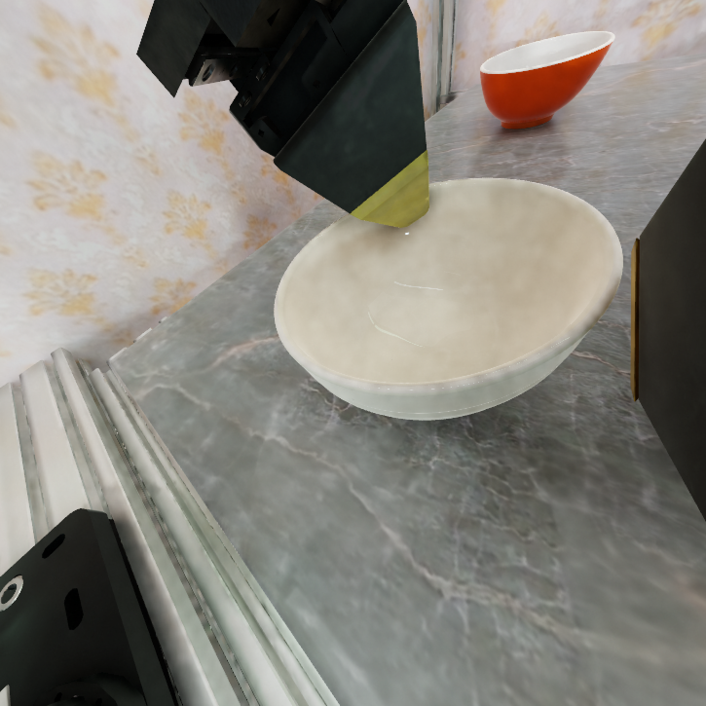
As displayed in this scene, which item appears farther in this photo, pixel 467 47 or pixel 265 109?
pixel 467 47

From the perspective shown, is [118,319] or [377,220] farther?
[118,319]

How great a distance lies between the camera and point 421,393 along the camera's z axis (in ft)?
0.21

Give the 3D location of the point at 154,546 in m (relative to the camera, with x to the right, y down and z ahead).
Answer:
(-0.102, 0.098, 0.129)

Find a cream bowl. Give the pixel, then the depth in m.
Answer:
[356, 312], 0.150 m

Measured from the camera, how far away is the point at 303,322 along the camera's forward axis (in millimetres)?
119

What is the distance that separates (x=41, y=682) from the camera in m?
0.09

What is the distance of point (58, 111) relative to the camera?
204 millimetres

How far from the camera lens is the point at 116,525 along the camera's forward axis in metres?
0.14

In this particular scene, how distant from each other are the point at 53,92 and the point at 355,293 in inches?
11.44

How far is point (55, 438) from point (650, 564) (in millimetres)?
329

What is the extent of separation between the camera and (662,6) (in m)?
0.35

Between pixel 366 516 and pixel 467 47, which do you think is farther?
pixel 467 47

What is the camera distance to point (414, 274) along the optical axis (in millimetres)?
153

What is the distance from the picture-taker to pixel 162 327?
235mm

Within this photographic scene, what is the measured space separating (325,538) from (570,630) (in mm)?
86

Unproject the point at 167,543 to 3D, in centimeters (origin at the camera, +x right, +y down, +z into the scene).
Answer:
(-10.8, 11.0, 14.7)

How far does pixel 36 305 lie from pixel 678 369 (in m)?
0.40
